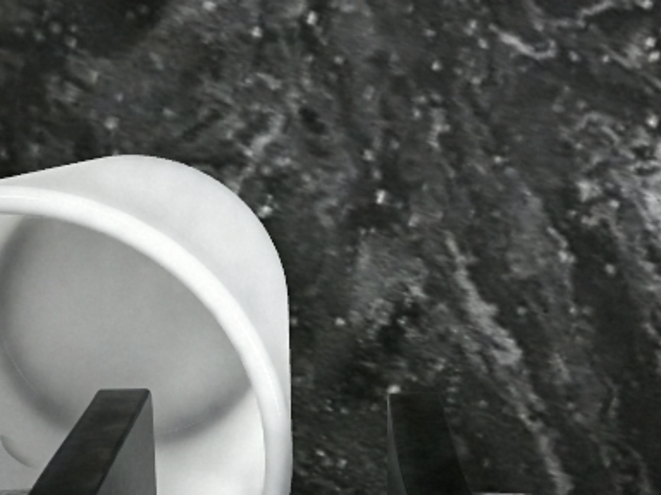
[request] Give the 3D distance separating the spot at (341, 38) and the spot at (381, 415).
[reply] Close to 8.1 cm.
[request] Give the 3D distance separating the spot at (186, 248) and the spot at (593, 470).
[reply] Close to 13.0 cm.
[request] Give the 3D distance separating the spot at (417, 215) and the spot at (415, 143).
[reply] Close to 1.5 cm.
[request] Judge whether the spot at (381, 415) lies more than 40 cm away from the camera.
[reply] No.
